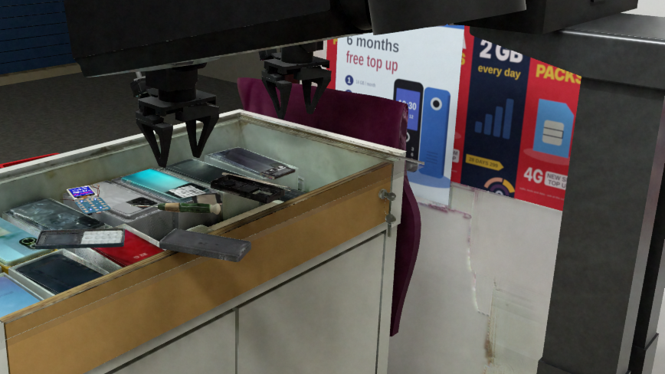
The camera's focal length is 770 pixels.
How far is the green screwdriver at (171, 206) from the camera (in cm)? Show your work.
Actual size ≈ 11.7 cm
Endpoints: (140, 205), (220, 209)
Size in pixels = √((220 − 140)² + (209 − 205)²) = 80 px
Depth = focal length × actual size / size in pixels = 770 × 11.7 / 80 = 112.6 cm
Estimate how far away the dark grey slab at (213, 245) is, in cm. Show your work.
Actual size ≈ 11.3 cm
Endpoints: (164, 237), (248, 252)
Size in pixels = √((248 − 164)² + (252 − 237)²) = 85 px
Depth = focal length × actual size / size in pixels = 770 × 11.3 / 85 = 102.4 cm
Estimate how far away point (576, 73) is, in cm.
67.8
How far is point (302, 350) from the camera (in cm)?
130.4
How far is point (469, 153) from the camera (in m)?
1.799
